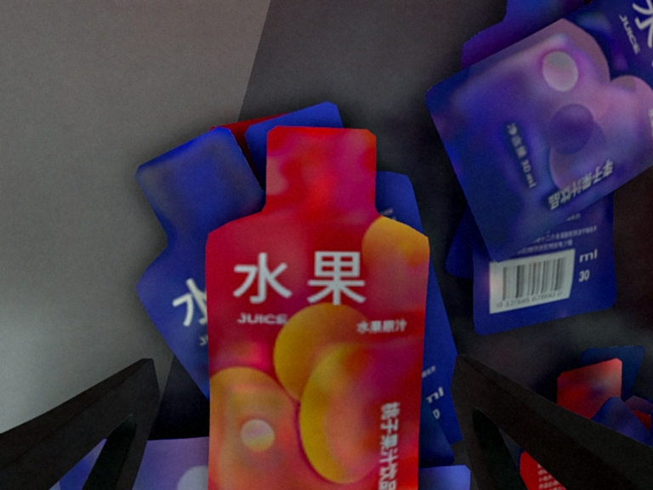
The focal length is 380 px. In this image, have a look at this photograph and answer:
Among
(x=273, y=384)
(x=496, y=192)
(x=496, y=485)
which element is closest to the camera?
(x=496, y=485)

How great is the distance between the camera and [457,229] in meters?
0.150

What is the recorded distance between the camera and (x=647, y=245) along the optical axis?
178 millimetres

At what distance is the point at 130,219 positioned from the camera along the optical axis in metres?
0.126

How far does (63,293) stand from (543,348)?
0.192m

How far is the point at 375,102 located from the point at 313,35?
0.031 m

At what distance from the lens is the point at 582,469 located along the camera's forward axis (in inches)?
2.46

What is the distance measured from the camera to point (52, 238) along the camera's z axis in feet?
0.399

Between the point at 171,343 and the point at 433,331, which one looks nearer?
the point at 171,343

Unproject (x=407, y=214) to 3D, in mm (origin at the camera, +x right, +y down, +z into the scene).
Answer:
(29, -11, 134)

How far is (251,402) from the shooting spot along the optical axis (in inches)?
4.41

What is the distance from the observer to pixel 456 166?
128 mm

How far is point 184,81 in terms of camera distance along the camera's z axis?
12.4 cm

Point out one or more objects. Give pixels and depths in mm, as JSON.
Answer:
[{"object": "red sachet", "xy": [275, 340], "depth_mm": 111}]

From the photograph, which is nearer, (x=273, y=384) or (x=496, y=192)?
(x=273, y=384)

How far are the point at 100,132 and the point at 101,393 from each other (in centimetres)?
8.1

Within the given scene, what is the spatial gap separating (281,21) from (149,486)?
154mm

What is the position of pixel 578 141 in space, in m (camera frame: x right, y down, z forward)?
(0.087, -0.036, 0.132)
